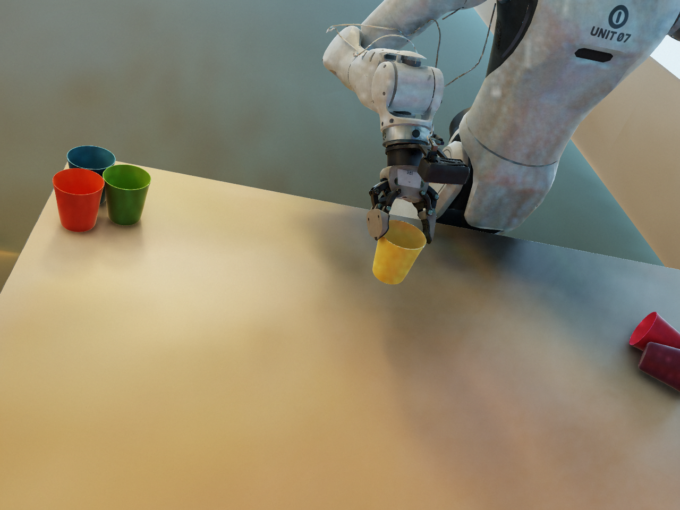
### Please tell me the depth of the surface at (172, 176) as seen from the camera. Give it in centimetres.
approx. 124.6 cm

### Report the depth value at the yellow plastic cup located at (403, 252). Give it in centimetres.
approx. 97.5 cm

### Please verify whether the lens is less than 200 cm from the orange red plastic cup located at (85, 195).
yes

### is the surface at (341, 293) closer than 50 cm to the camera
no

### Relative to the surface at (104, 351), how far back does the surface at (668, 426) sit (centimetres)?
approx. 18.1 cm

### What depth would a depth sensor at the camera report for the green plastic cup located at (122, 197) (centimetres)?
approx. 103.9 cm

### Camera distance of the surface at (60, 240) (centimetres)?
approx. 101.8 cm

### How far off is the surface at (126, 354) from whoever took this picture (centimetres)?
approx. 87.4 cm

